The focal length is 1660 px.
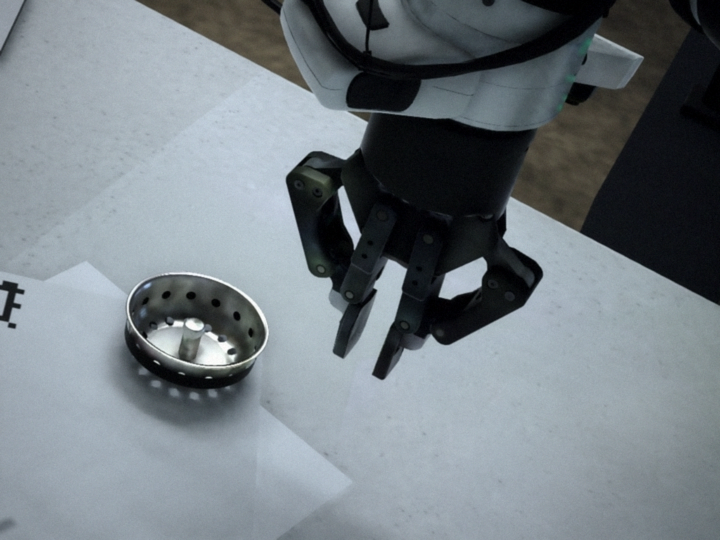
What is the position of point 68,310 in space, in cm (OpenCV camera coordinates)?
(-16.6, 2.3, 94.5)

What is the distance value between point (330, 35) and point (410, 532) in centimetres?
31.9

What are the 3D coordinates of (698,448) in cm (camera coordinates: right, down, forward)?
(20.8, 11.0, 101.8)

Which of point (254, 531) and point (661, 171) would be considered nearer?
point (254, 531)

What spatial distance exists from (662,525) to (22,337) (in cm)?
37.9

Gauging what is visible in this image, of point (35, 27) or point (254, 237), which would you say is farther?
point (35, 27)

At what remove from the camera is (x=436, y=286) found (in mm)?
814

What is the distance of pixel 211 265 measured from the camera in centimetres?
102.0

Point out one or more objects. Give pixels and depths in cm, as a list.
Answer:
- sink drain strainer [182,297]: 95.9 cm

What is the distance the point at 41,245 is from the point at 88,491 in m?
0.200

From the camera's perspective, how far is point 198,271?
1012 mm

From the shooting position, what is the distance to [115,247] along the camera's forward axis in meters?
1.007

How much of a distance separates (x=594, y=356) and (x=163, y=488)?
0.329 m

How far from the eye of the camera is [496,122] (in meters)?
0.707

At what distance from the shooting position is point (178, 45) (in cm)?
121.2

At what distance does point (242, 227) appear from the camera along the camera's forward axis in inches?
41.73

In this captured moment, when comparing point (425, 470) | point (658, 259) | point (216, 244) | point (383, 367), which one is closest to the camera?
point (383, 367)

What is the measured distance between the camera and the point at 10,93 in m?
1.101
